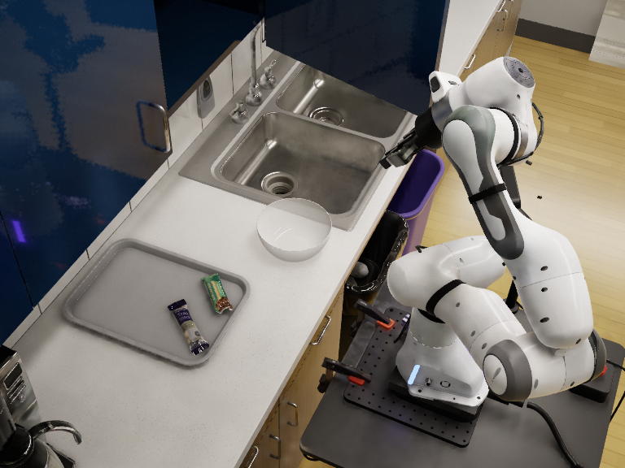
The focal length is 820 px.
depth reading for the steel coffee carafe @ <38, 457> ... 157 centimeters
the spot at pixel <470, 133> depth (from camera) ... 131 centimeters
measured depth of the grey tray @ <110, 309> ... 204 centimeters
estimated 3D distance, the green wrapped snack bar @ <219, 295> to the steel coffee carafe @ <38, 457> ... 63 centimeters
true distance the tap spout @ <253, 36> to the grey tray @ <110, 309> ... 96 centimeters
